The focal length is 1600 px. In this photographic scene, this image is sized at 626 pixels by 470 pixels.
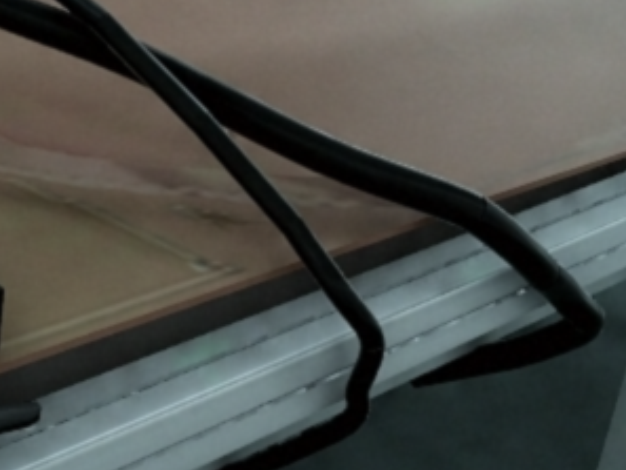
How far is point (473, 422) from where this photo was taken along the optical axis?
1830mm

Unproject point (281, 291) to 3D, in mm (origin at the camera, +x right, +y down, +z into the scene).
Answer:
(-8, 15, 410)

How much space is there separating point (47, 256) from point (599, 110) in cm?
22.0

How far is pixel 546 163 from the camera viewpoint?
1.518ft

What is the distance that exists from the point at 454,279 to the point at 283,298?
0.160 ft

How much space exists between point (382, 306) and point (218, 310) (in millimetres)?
44

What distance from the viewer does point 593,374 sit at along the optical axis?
1985 mm

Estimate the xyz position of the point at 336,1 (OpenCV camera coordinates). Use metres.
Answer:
(0.008, -0.084, 0.575)

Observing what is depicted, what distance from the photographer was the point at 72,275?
0.352 meters

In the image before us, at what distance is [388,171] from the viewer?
15.67 inches

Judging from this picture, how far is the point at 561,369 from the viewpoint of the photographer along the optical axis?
1.981m

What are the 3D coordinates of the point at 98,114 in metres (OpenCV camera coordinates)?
(-0.059, -0.033, 0.440)

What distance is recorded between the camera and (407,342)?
1.370 feet

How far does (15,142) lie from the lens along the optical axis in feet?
1.357

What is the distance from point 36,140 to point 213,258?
0.242 feet

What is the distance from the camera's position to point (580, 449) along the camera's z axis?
71.51 inches
